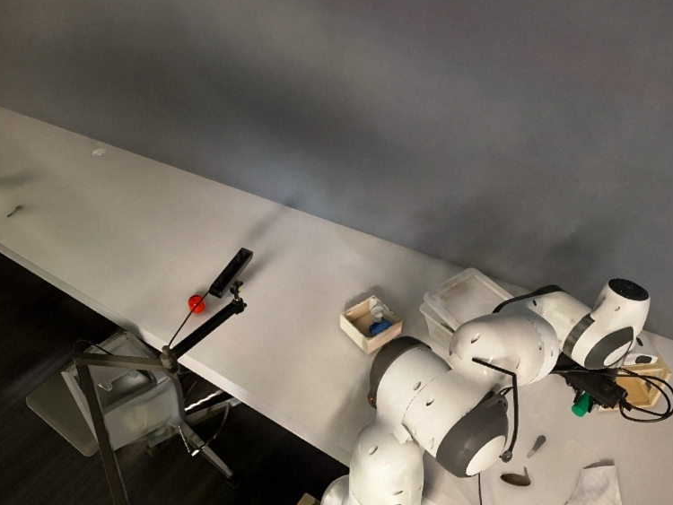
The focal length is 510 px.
dist the wooden box located at (355, 326) to point (314, 204) (feet): 2.0
lens-to-wooden box located at (355, 326) distance (feet): 5.2
distance camera to point (156, 26) (feet): 6.4
deeper object, point (224, 143) vs point (446, 349): point (224, 143)
